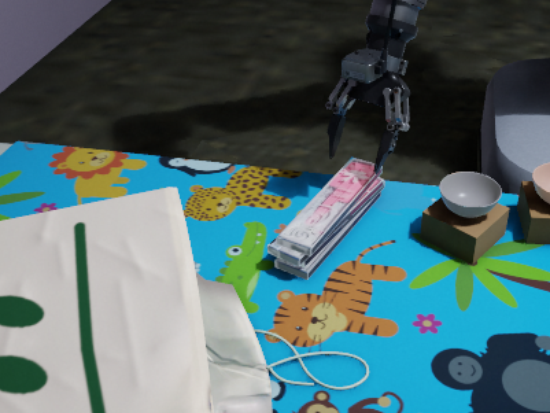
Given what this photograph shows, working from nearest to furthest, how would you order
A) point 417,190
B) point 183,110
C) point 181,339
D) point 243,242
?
point 181,339
point 243,242
point 417,190
point 183,110

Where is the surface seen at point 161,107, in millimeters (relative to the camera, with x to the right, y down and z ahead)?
(-344, -300, 2169)

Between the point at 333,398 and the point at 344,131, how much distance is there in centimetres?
134.3

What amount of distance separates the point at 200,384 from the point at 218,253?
343 mm

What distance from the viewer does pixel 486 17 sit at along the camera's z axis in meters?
2.633

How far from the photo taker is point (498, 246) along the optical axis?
3.026 ft

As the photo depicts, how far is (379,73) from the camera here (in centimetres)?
86.4

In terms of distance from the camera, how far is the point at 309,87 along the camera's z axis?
2.237m

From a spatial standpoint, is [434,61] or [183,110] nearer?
[183,110]

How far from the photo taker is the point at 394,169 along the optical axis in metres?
1.849

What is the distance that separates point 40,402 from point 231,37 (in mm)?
2105

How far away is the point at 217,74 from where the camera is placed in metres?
2.331

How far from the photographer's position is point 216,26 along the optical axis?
8.692 feet

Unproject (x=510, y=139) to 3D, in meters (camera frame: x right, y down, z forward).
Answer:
(0.501, -0.143, 1.477)

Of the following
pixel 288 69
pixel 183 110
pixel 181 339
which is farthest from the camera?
pixel 288 69

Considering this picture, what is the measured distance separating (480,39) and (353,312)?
1.899 meters

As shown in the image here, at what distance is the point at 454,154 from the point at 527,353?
1.175m

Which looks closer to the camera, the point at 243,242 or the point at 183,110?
the point at 243,242

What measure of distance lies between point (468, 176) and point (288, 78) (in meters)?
1.428

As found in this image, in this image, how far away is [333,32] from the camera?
101.22 inches

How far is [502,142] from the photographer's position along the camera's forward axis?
1.484 metres

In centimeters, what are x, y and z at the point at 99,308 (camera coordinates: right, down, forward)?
(-15.9, 9.2, 66.0)

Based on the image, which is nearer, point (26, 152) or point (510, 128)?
point (26, 152)
